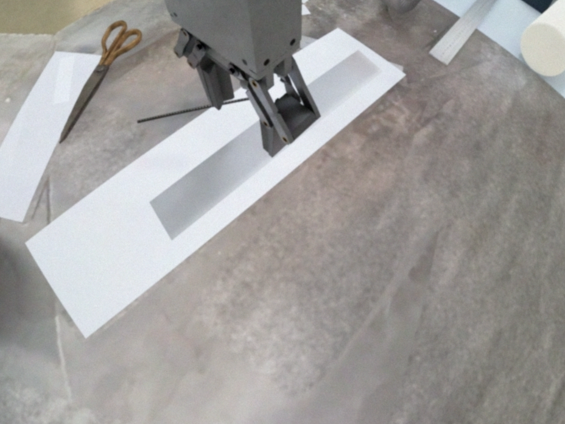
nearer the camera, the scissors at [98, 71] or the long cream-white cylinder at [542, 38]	The scissors
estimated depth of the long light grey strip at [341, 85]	444 millimeters
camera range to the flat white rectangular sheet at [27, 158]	362 millimeters
